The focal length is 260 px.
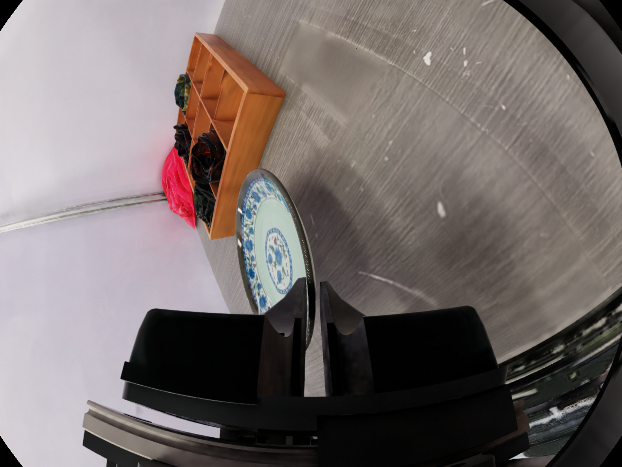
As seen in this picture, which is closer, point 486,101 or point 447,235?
point 486,101

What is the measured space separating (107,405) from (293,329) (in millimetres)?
615

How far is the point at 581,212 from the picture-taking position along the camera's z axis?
8.3cm

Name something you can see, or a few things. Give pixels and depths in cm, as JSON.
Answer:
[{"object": "black rolled cloth", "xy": [184, 142], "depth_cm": 44.0}]

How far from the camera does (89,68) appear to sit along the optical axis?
1.065 ft

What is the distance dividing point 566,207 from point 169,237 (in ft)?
2.692

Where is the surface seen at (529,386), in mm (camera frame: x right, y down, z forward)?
(153, 107, 109)

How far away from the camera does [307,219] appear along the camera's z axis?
273 mm

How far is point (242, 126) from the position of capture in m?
0.269

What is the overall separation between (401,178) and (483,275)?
3.59 inches

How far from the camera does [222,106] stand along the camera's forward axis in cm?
31.8

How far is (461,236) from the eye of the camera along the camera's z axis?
14.9 centimetres

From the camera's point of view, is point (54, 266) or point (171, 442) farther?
point (54, 266)

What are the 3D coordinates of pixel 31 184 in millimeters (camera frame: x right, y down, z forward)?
(-777, -137, 391)

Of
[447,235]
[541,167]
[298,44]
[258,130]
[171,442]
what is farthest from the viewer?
[258,130]

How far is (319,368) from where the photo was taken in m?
0.309

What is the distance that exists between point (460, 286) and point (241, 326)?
0.166m

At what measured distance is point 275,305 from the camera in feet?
0.324
